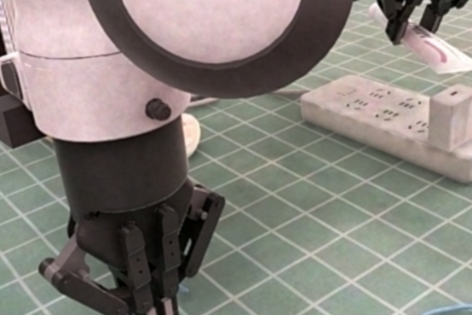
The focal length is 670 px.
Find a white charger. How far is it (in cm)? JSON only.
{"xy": [451, 129], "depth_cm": 60.3}
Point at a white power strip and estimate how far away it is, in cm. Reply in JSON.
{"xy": [337, 107], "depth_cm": 72.1}
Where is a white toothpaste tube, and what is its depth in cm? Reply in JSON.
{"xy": [448, 61], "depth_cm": 69.5}
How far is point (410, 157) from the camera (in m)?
0.657
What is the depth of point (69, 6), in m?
0.318
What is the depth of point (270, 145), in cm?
72.0
